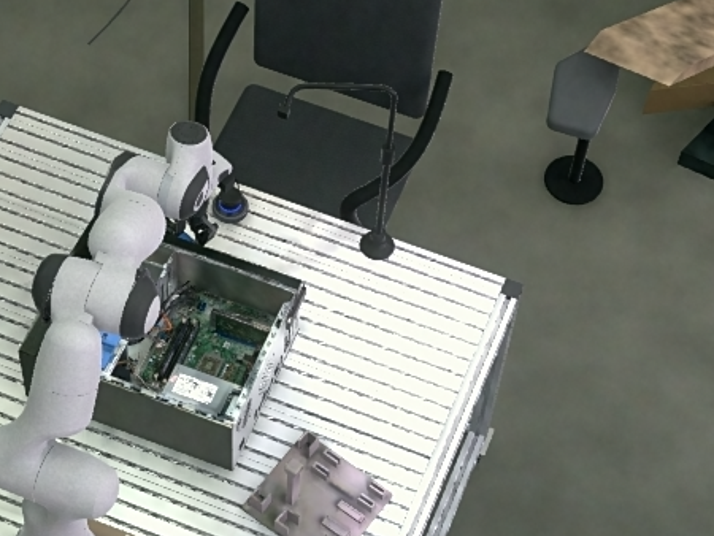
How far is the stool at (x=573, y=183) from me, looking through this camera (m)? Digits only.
5.06
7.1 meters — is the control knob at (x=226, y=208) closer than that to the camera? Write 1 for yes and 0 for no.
1
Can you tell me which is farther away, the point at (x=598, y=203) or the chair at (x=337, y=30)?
point at (x=598, y=203)
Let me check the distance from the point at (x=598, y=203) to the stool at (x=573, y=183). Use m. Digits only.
0.09
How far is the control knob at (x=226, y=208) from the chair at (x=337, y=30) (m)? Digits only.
0.58
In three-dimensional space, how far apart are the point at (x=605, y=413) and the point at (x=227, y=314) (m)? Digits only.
1.28
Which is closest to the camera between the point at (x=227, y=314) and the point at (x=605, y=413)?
point at (x=227, y=314)
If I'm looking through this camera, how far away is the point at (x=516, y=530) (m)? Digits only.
4.50
